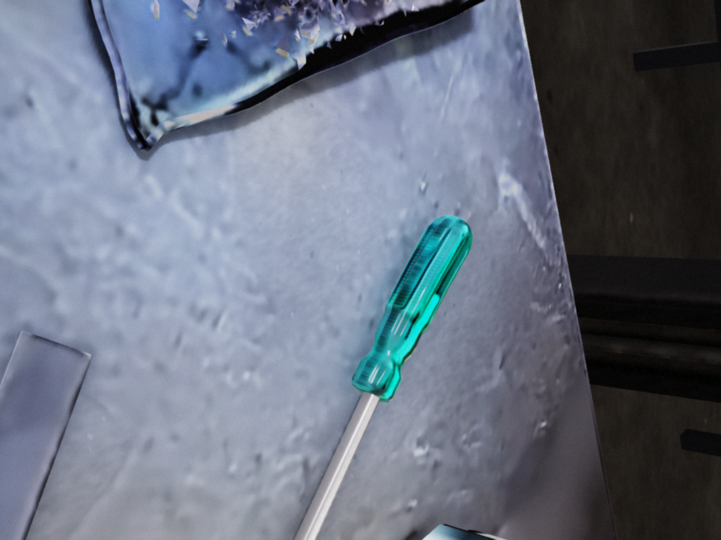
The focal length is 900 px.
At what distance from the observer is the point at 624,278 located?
0.848 metres

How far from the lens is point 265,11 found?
1.131ft

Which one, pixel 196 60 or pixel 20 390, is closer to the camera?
pixel 20 390

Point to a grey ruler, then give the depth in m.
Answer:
(27,418), 0.289 m

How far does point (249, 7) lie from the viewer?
343 mm

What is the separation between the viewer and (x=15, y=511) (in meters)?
0.287

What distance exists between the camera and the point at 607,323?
840mm

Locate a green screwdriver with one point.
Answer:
[429,287]

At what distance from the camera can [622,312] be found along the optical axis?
80.7 centimetres

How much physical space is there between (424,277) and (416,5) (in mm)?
122

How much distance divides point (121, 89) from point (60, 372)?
0.096 m

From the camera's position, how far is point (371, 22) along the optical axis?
38.5cm

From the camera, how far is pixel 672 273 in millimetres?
835

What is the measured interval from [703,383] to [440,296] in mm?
464

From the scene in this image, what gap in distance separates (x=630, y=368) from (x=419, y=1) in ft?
1.745

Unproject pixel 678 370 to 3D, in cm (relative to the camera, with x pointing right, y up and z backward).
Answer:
(28.5, -9.0, -80.5)

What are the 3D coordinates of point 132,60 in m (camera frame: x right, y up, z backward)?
(-0.077, 0.071, -0.307)

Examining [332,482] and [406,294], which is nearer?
[332,482]

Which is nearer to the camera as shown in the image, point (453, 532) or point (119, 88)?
point (119, 88)
